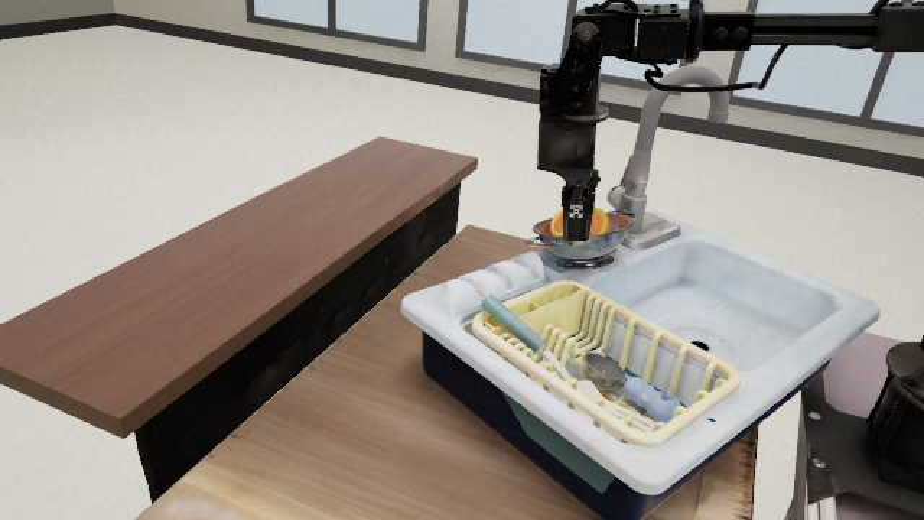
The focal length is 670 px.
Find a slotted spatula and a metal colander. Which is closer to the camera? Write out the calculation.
Slotted spatula: pixel (526, 331), depth: about 53.9 cm
Metal colander: pixel (576, 250), depth: about 64.4 cm
Depths: 53.9 < 64.4
Closer: slotted spatula
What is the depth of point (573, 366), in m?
0.61
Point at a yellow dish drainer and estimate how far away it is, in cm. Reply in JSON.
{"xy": [555, 315], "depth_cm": 59.3}
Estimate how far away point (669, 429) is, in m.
0.45
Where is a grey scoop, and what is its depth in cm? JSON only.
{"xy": [607, 371], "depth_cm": 58.0}
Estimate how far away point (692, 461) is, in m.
0.44
